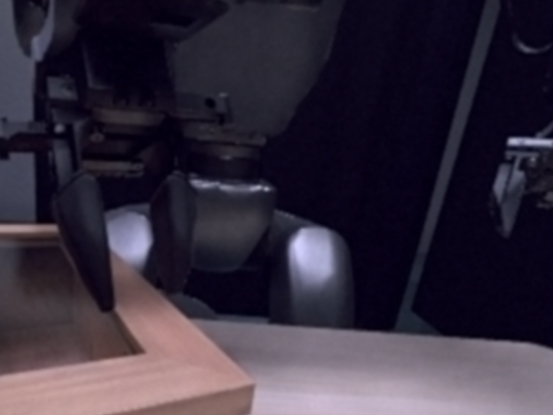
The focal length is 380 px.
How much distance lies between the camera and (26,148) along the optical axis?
14.8 cm

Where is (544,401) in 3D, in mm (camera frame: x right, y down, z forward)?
(181, 145, 313)

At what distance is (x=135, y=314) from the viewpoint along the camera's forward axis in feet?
0.418

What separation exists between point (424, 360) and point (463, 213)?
1.598 metres

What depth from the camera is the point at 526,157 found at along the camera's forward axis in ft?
1.158

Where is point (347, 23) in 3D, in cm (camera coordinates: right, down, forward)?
(22.1, -70.6, 181.6)

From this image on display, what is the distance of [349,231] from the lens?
1.945 metres

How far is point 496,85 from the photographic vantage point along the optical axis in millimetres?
1832

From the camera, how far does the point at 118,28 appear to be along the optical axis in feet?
0.424

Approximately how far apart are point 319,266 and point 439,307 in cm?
153.6

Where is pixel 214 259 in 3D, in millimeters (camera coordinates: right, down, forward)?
(-85, 69, 465)

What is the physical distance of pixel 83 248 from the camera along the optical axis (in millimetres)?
123

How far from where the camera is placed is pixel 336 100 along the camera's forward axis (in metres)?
1.855

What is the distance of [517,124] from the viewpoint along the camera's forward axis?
1.665 metres

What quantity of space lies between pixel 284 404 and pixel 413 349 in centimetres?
16.7
